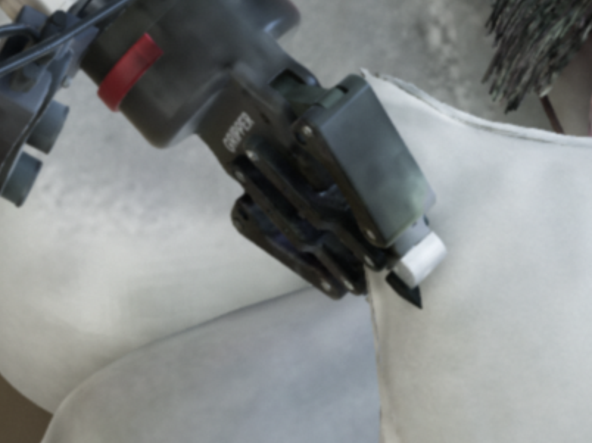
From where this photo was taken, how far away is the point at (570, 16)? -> Roughly 1.75m.
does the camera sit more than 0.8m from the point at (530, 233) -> Yes.
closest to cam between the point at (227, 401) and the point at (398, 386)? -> The point at (398, 386).
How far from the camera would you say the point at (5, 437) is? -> Roughly 2.19m.
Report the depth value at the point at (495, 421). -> Roughly 1.52m.
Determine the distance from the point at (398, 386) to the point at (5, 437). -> Roughly 0.68m.
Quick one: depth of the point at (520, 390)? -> Roughly 1.52m.
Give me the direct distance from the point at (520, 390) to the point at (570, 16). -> Roughly 0.27m.
